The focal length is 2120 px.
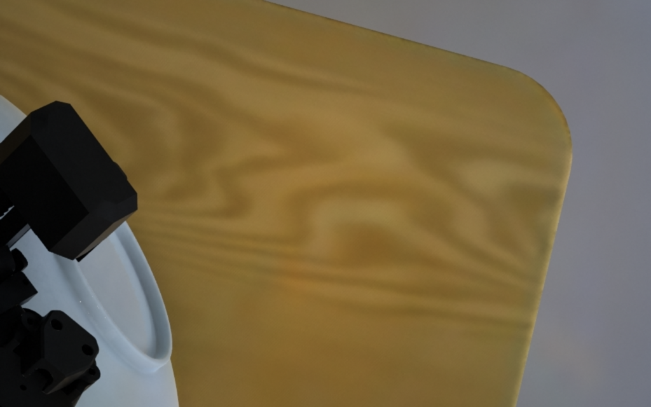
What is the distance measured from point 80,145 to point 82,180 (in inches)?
0.72

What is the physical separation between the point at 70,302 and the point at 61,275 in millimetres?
15

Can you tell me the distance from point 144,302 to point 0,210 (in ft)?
0.67

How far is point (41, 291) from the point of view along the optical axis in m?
1.03

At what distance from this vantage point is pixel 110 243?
115.3 centimetres

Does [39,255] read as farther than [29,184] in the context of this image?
Yes

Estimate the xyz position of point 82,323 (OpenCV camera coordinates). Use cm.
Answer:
(-12.1, 6.0, 105.4)

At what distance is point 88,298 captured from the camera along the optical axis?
1059 mm

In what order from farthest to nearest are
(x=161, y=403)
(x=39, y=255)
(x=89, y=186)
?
(x=161, y=403), (x=39, y=255), (x=89, y=186)

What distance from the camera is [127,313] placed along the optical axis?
111.9 cm

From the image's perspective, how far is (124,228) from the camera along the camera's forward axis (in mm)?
1182

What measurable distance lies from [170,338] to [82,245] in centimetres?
21.2

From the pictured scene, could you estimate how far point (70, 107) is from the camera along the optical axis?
95.0cm

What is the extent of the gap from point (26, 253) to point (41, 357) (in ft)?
0.39

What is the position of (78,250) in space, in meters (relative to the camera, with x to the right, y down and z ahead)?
(-0.111, 0.021, 0.950)

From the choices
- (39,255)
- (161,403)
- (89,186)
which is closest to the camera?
(89,186)

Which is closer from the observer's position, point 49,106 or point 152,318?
point 49,106

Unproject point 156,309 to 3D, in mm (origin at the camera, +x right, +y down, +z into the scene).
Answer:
(-93, 58, 1170)

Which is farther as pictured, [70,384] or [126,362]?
[126,362]

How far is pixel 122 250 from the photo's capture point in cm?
117.3

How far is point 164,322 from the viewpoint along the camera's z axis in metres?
1.16

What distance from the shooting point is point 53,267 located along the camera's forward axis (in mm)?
1053

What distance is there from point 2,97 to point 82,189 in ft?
0.80
